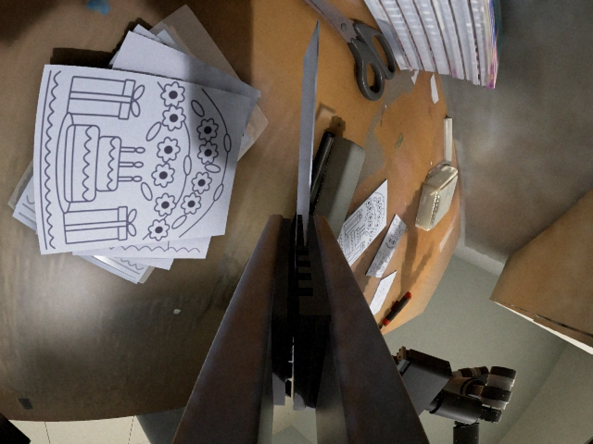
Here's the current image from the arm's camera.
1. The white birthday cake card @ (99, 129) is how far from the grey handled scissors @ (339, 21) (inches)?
Roughly 8.0 inches
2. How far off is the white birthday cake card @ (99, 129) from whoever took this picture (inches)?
Roughly 3.9 inches
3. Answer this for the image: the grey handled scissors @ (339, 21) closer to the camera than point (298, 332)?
Nope
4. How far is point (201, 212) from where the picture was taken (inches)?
Roughly 6.4 inches
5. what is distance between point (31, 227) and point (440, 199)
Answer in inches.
Roughly 24.2 inches
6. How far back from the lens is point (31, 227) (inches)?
Roughly 3.6 inches
